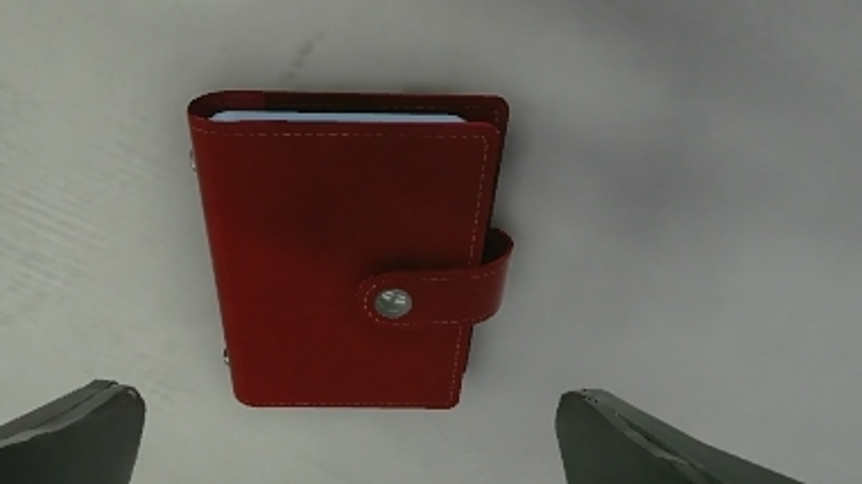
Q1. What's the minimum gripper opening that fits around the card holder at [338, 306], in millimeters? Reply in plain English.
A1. Side to side, the width of the card holder at [338, 306] is about 85 millimeters.

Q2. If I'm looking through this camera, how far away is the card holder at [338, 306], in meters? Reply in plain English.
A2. In camera coordinates, the card holder at [338, 306] has a depth of 0.206 meters.

